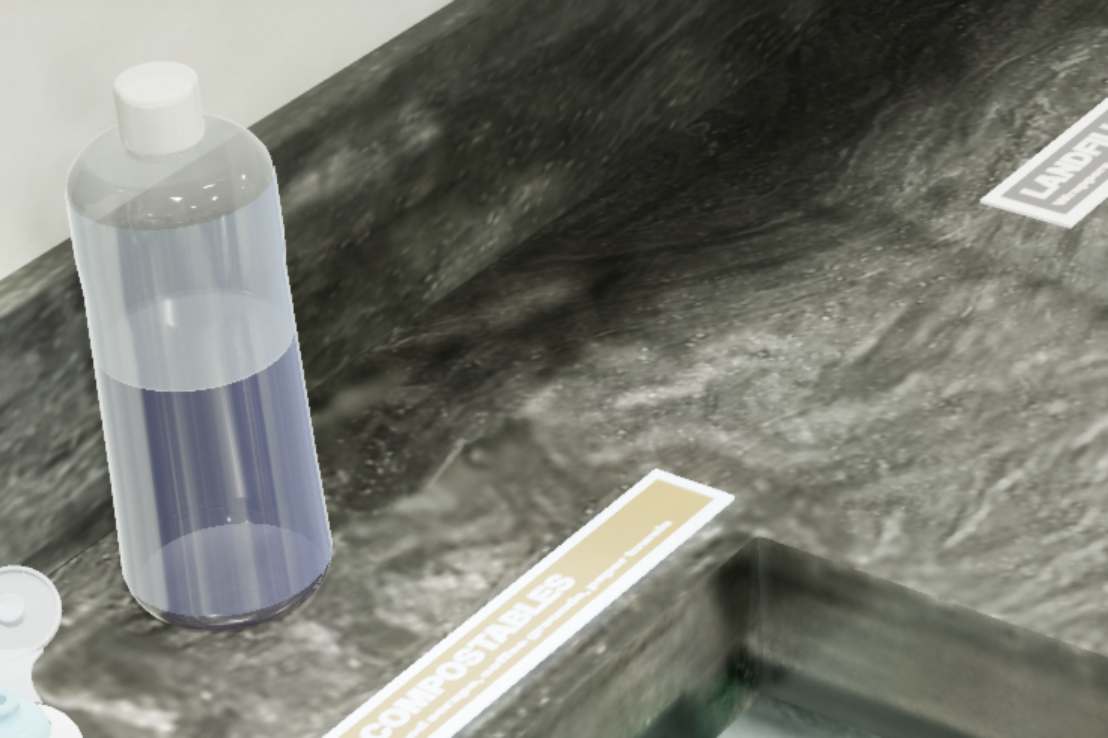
Does the clear container near (x=208, y=262) fit in 3 centimetres of space side to side? (yes/no)
=> no
Camera-to-clear container near (x=208, y=262) range (cm)? Just the number.
=> 107.7
